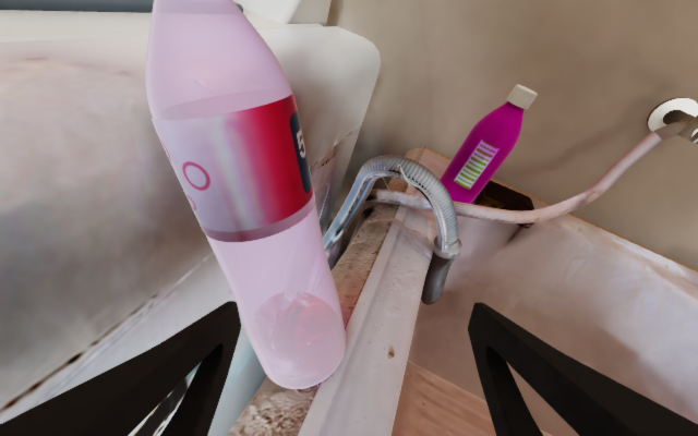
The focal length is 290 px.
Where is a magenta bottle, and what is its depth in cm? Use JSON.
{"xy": [492, 150], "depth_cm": 39.3}
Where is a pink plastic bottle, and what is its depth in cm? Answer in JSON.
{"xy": [269, 210], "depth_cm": 12.8}
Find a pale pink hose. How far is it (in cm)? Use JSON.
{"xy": [506, 217], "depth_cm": 38.6}
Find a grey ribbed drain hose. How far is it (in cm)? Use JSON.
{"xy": [389, 168], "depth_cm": 30.5}
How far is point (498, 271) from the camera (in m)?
0.547
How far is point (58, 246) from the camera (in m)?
0.110
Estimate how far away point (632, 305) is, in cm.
49.7
